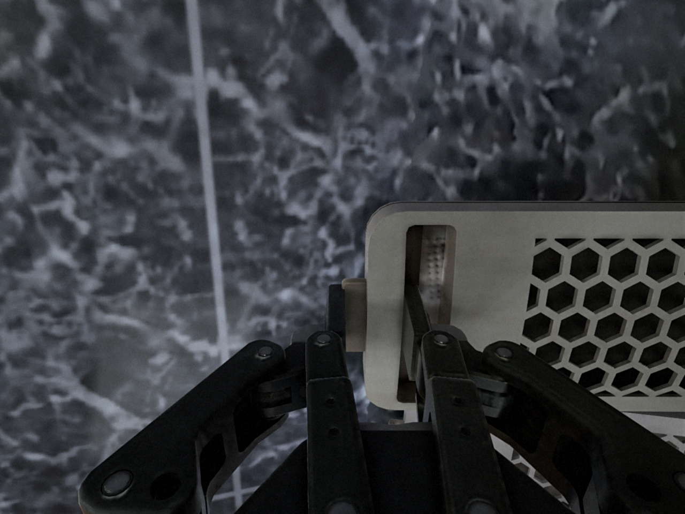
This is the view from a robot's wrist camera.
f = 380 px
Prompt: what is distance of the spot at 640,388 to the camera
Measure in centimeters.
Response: 16.6 cm

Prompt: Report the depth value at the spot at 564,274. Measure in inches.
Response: 5.8 in

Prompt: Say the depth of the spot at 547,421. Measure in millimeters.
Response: 101 mm

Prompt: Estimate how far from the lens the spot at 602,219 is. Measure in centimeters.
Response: 14.2 cm

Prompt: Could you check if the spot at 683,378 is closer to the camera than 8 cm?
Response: No

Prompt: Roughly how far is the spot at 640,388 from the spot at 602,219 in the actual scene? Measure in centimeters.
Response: 8.3 cm

